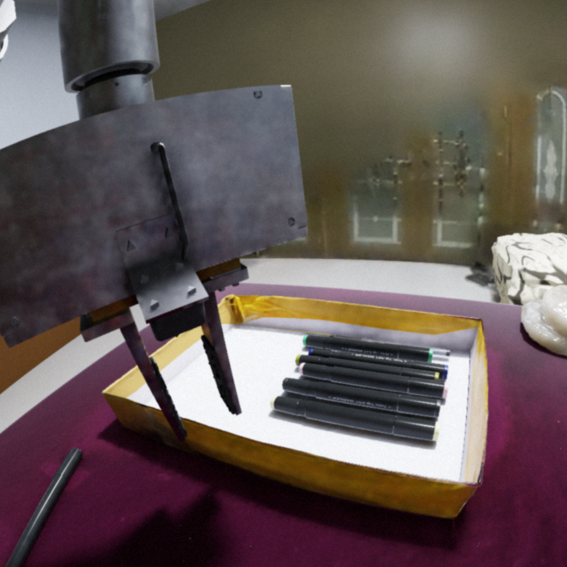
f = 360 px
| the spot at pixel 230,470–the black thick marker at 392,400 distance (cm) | 14.8 |
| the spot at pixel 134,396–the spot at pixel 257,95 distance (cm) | 30.0 |
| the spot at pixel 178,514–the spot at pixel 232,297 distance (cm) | 31.1 |
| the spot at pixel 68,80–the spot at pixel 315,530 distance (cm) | 28.3 |
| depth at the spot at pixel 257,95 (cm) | 15.8 |
